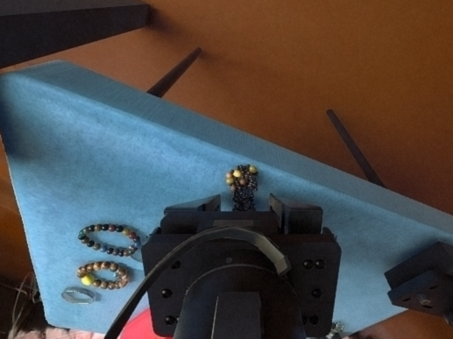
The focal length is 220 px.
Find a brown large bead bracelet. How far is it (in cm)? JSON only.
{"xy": [103, 285], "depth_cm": 32.5}
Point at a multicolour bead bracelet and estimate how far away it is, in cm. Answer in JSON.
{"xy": [109, 250], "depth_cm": 27.0}
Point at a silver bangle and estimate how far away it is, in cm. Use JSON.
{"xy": [82, 291], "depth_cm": 34.7}
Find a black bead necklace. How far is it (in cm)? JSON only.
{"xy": [244, 182], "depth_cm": 20.1}
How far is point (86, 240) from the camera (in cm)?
25.9
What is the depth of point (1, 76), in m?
0.15
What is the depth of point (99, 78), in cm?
19.5
